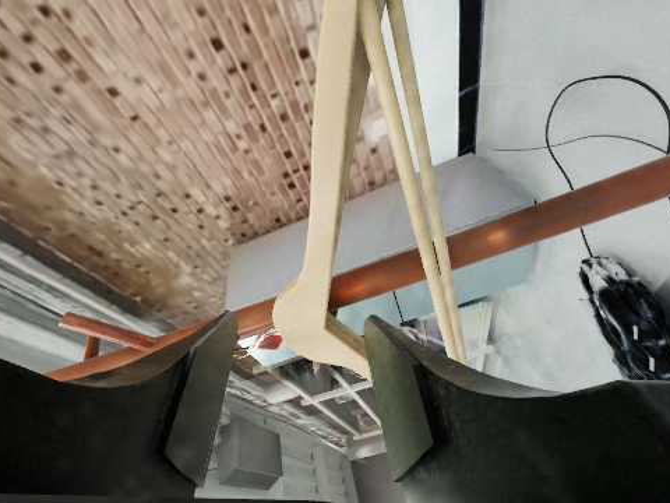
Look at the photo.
* **the pale wooden hanger @ (303,317) range from camera:** 25.2 cm.
* **camera-nearest of the brown wooden coat stand @ (473,239) and the surface at (351,252):** The brown wooden coat stand @ (473,239).
* **the surface at (510,200) camera range:** 133.5 cm.
* **further back: the surface at (635,146) or the surface at (422,310):** The surface at (422,310).
* **lens-to-surface at (425,136) distance:** 19.6 cm.
